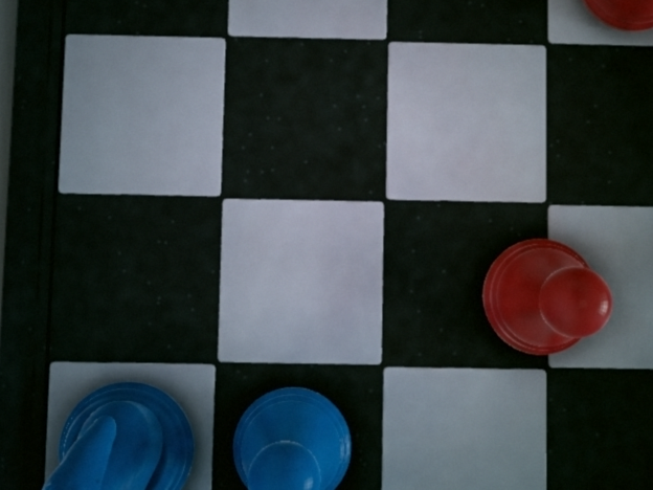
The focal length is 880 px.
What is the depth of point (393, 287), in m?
0.116
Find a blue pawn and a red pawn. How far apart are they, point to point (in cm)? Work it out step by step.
Blue pawn: pixel (291, 446), depth ≈ 9.5 cm
Red pawn: pixel (550, 287), depth ≈ 9.6 cm
Gap across the image ≈ 3.3 cm
Depth gap = 9.6 − 9.5 = 0.1 cm
Distance = √(gap across the image² + depth gap²) = √(3.3² + 0.1²) = 3.3 cm
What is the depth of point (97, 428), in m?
0.091
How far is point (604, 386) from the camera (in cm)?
11.5
